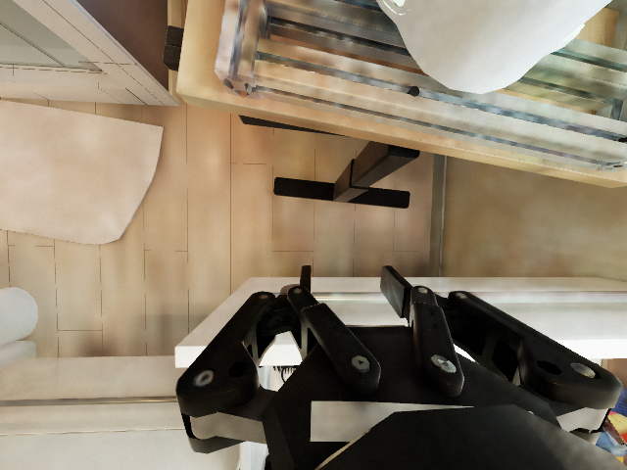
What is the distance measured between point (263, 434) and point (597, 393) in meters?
0.10

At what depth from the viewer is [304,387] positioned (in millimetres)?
63

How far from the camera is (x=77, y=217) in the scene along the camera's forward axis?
92.8 centimetres

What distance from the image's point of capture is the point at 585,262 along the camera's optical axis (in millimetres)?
466

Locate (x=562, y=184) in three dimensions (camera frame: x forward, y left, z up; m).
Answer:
(0.509, -0.624, 0.126)

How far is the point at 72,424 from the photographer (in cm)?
41.6

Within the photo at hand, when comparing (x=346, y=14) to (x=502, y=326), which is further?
(x=346, y=14)

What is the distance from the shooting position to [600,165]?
0.25 meters

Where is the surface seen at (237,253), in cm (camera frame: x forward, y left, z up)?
(97.7, 36.5, -8.7)

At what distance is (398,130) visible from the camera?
250 millimetres

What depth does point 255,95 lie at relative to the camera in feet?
0.76

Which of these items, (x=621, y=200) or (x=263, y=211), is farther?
(x=263, y=211)

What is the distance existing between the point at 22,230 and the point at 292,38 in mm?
1477

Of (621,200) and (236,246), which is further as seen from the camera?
(236,246)

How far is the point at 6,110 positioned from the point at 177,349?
156.7 cm

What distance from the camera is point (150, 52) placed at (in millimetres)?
755

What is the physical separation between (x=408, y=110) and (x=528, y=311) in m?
0.28
